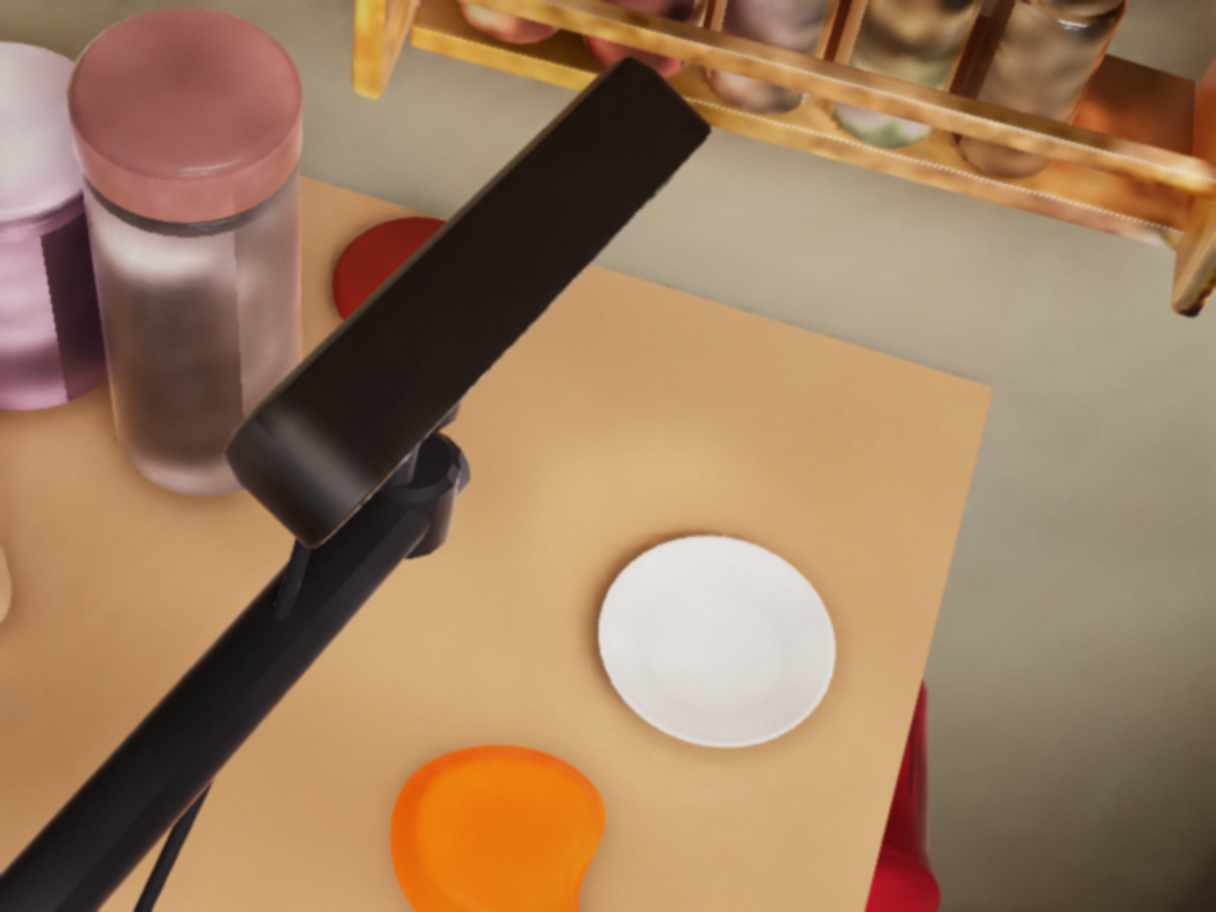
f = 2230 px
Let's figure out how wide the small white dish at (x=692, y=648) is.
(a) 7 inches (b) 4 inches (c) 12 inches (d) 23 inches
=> (b)
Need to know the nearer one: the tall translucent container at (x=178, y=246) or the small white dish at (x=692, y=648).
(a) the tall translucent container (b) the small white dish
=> (a)
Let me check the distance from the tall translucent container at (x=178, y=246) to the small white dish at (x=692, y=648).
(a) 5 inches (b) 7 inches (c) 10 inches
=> (c)
